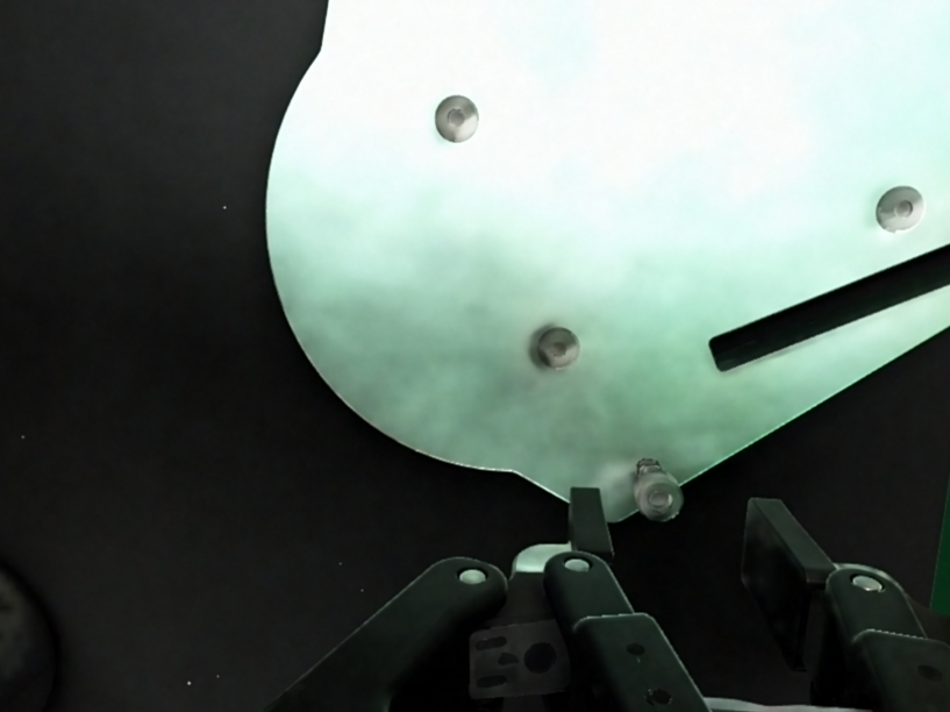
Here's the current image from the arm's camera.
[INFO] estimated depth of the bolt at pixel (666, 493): 18.3 cm
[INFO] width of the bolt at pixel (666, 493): 1.2 cm
